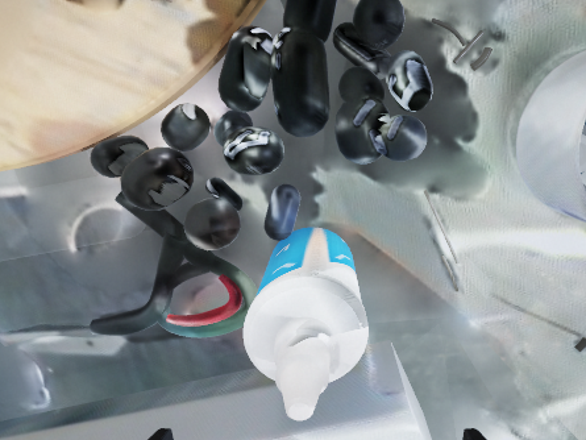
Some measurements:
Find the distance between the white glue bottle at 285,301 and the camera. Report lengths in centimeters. I'd say 13.6 centimetres.
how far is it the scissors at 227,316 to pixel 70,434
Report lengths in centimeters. Somewhere around 10.5 centimetres.
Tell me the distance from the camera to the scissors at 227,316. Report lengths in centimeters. Estimated at 20.8 centimetres.
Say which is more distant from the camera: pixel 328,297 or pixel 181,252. Probably pixel 181,252.
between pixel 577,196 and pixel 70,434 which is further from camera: Pixel 70,434 is more distant.
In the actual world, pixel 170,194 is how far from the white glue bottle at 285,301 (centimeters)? About 7.9 centimetres.
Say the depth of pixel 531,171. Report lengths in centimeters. Its depth is about 17.1 centimetres.
